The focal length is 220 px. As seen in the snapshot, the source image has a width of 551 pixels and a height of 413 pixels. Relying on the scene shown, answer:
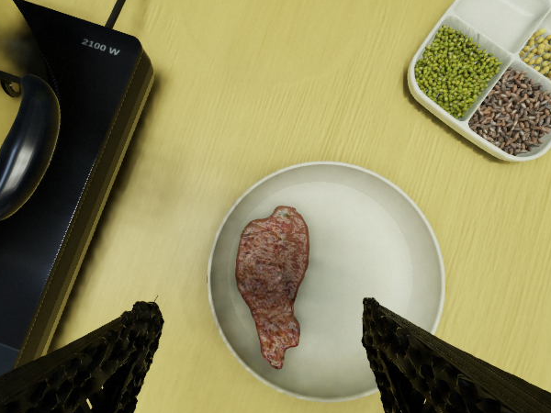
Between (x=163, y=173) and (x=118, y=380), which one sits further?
(x=163, y=173)

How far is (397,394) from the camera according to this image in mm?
67

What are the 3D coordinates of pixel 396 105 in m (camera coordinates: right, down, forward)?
(0.130, -0.108, 0.254)

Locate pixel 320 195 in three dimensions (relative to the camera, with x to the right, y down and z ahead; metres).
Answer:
(0.046, -0.011, 0.234)

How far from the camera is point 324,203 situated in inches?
9.20

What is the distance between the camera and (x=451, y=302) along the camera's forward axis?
0.230 meters

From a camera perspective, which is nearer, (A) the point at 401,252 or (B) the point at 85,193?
(B) the point at 85,193

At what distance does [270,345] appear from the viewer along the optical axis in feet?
0.648

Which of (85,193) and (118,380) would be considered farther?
(85,193)

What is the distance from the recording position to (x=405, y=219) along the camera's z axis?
0.221m

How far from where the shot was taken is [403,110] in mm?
253

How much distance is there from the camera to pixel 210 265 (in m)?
0.194

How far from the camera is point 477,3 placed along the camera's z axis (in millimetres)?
267

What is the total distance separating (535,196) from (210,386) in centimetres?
38.9

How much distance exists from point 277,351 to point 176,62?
315 mm

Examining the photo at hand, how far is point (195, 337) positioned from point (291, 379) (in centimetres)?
10.2

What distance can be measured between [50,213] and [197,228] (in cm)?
11.7
